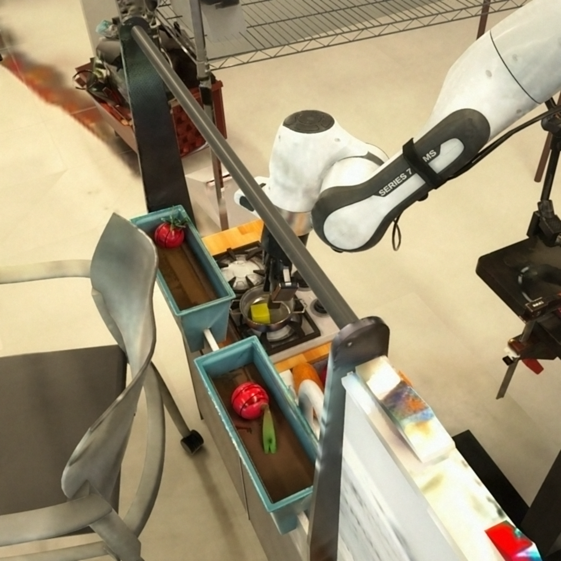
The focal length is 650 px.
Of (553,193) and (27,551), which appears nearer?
(27,551)

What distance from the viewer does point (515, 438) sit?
65.97 inches

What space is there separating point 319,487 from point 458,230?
1.679 meters

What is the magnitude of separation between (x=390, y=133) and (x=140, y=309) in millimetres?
1819

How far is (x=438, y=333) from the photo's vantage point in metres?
1.924

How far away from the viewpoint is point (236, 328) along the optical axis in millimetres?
1181

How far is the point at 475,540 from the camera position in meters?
0.458

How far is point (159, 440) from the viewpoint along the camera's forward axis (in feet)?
3.935

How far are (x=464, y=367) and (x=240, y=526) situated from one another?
2.496 feet

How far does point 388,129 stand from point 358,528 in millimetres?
2183

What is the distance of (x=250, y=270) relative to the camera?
50.81 inches

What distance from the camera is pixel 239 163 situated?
2.379 feet

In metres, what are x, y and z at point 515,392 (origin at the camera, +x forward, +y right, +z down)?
(1.772, 0.643, 0.306)

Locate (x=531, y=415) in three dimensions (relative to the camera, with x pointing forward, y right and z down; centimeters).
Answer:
(172.1, 66.7, 35.8)

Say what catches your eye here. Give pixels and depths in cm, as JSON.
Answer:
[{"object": "red toy", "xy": [167, 237], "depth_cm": 116.1}, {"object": "chair", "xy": [58, 496], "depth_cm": 112.0}]

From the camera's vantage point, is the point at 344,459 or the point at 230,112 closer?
the point at 344,459

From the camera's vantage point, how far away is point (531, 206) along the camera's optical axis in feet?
7.593

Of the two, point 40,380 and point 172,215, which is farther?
point 40,380
